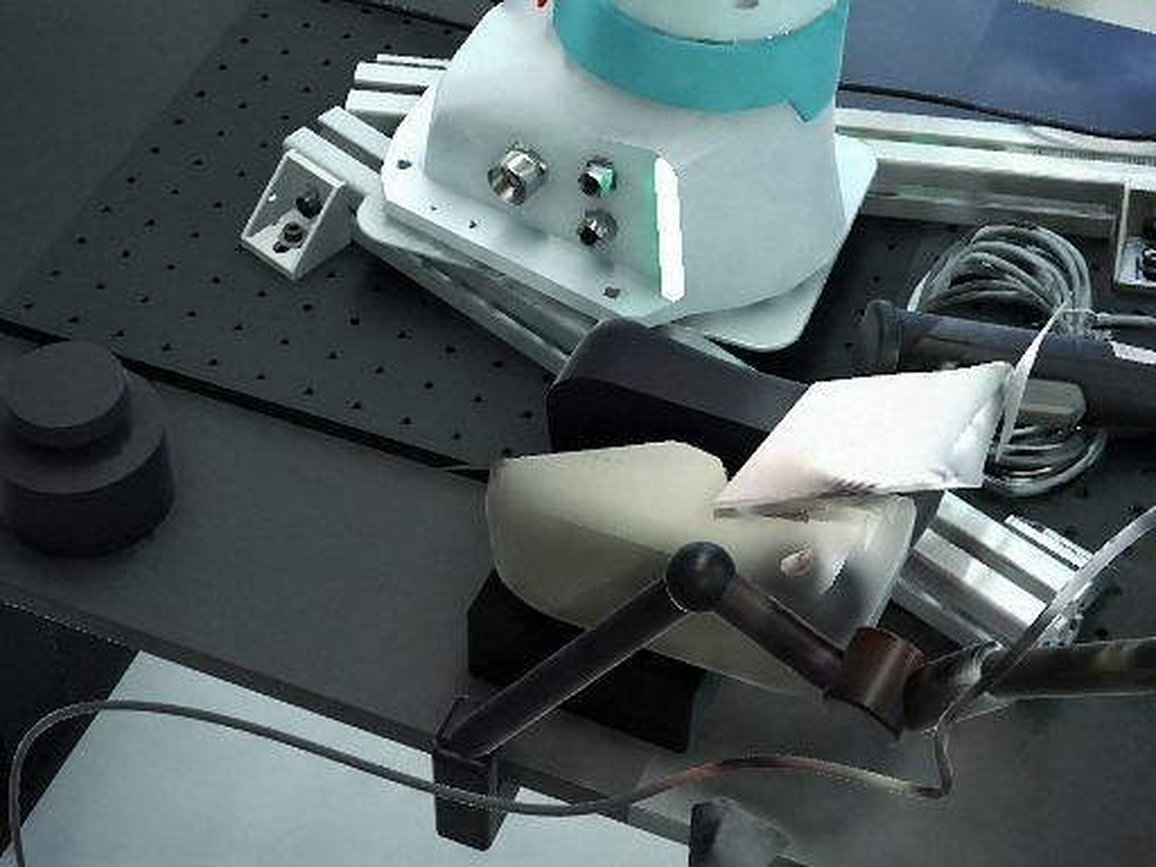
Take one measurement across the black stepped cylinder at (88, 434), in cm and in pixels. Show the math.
True span ≈ 9.6 cm
Edge pixels: (88, 343), (88, 557)
Span in pixels = 557 - 343 = 214 px
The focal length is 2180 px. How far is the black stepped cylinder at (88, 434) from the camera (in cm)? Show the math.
Depth = focal length · true span / span in pixels = 2180 · 9.6 / 214 = 97.8 cm
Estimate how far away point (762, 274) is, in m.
1.000
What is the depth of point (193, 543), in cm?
98.5
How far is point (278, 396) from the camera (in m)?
1.032
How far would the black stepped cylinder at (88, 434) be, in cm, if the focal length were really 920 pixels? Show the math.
Depth = focal length · true span / span in pixels = 920 · 9.6 / 214 = 41.3 cm
